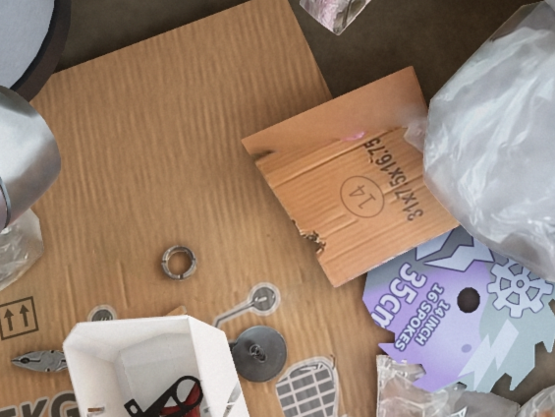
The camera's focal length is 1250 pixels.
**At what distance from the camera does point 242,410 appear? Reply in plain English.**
Around 1.27m.

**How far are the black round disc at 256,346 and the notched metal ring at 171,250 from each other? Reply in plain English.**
approx 0.14m

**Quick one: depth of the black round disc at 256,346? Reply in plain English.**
I'd say 1.32m.

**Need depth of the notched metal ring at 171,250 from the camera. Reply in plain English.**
1.37m from the camera.

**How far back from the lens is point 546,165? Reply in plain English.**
Point 546,165 sits about 1.26m away.

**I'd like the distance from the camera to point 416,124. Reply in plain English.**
Point 416,124 sits about 1.34m away.

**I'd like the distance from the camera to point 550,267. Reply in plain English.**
About 1.28m from the camera.

